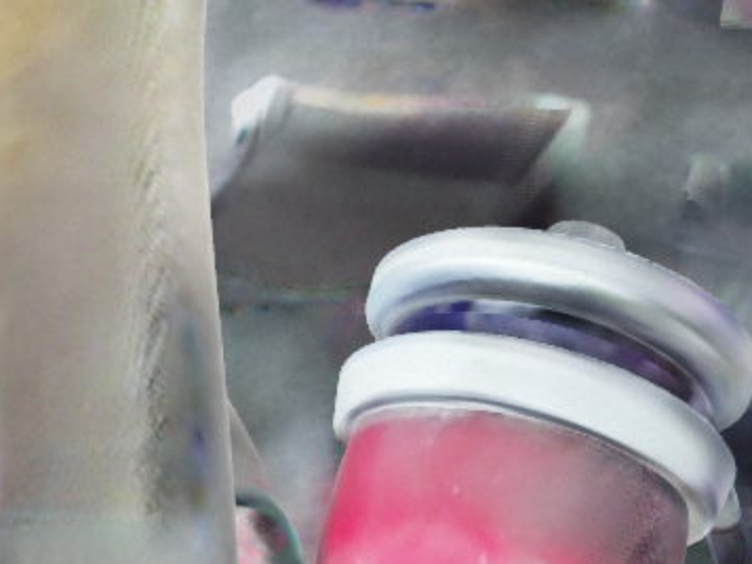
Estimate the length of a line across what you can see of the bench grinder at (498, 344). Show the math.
Real size ≈ 5.4 cm
Edge pixels: (366, 308), (743, 412)
Apparent size = √((743 - 366)² + (412 - 308)²) = 391 px
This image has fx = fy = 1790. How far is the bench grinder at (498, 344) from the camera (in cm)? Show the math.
Depth = focal length · real size / apparent size = 1790 · 5.4 / 391 = 24.7 cm
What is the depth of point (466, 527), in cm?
22.2
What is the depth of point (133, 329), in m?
0.124
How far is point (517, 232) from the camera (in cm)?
23.2
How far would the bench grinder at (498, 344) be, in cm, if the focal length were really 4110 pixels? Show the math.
Depth = focal length · real size / apparent size = 4110 · 5.4 / 391 = 56.8 cm
